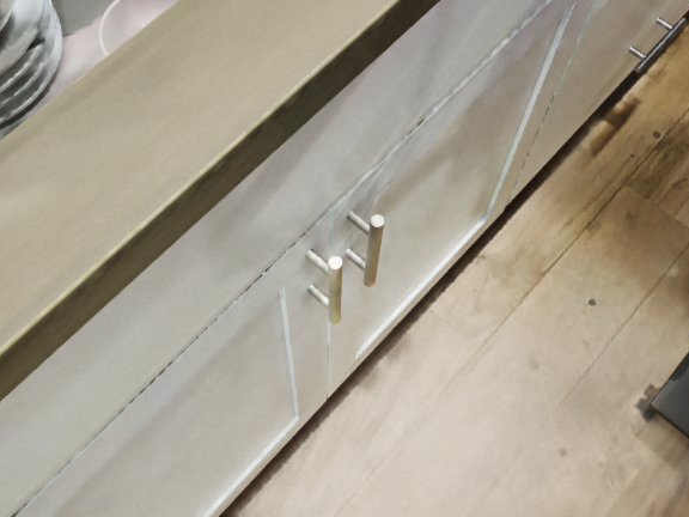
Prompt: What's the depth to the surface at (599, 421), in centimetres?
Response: approx. 133.4 centimeters

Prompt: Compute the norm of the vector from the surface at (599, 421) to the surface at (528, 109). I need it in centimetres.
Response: approx. 57.5 centimeters

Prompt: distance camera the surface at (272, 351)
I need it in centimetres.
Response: approx. 83.2 centimeters

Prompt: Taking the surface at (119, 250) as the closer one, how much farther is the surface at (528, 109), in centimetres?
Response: approx. 59.5 centimeters

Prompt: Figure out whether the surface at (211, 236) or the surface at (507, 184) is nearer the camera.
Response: the surface at (211, 236)

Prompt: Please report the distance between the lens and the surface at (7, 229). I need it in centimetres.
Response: approx. 42.0 centimeters

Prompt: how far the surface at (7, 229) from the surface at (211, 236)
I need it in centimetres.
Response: approx. 13.3 centimeters

